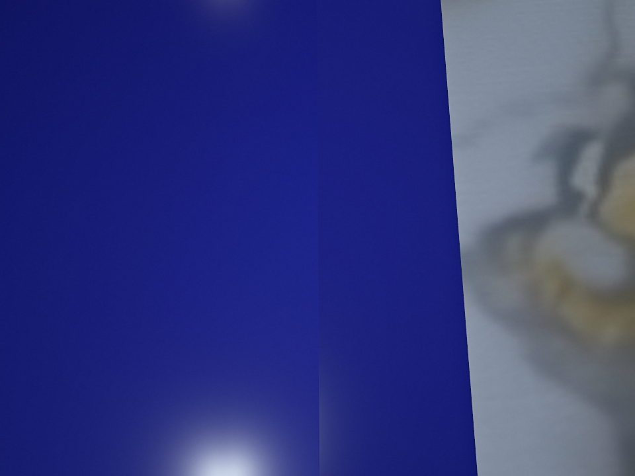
[INFO] far object the spot at pixel (266, 97) vs the spot at pixel (419, 188): the spot at pixel (266, 97)
[INFO] depth at the spot at pixel (467, 436): 8.2 cm
[INFO] the spot at pixel (161, 448) range from camera: 28.5 cm
[INFO] depth reading for the spot at pixel (316, 344): 29.7 cm
[INFO] lens-to-spot at pixel (45, 118) distance: 34.4 cm
[INFO] the spot at pixel (195, 355) observed depth: 29.8 cm
